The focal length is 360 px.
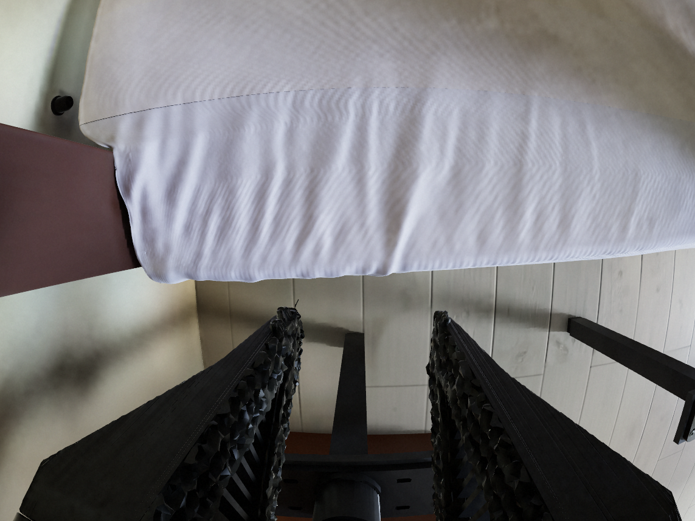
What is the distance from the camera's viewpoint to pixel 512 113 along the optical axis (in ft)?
0.915

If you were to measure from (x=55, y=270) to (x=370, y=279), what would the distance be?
2.152ft

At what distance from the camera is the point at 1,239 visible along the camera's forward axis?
0.474 feet

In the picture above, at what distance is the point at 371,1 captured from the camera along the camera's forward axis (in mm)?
287

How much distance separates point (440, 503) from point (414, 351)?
0.766 meters

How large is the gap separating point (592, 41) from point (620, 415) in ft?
3.495

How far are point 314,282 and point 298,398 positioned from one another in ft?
0.961

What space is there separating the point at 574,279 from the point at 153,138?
0.909 meters

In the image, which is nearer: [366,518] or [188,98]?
[366,518]

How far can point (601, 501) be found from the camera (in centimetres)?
2.9

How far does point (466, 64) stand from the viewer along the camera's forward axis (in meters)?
0.280

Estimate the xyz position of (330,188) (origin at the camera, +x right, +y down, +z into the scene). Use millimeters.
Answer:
(-14, -57, 279)

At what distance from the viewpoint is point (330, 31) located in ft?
0.922

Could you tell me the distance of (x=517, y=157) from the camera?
28.1cm

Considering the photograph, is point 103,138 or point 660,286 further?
point 660,286

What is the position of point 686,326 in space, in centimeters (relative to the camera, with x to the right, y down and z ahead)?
(107.9, 22.5, 77.6)

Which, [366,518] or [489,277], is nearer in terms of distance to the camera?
[366,518]

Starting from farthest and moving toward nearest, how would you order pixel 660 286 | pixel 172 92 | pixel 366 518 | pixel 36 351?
pixel 660 286, pixel 36 351, pixel 172 92, pixel 366 518

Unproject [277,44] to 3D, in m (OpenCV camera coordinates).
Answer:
(-0.064, -0.192, 0.277)

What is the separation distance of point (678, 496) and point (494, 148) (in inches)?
72.83

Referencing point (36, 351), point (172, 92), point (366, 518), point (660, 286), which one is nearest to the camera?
point (366, 518)

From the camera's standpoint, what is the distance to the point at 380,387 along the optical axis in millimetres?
823

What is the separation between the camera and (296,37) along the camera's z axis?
0.279 meters
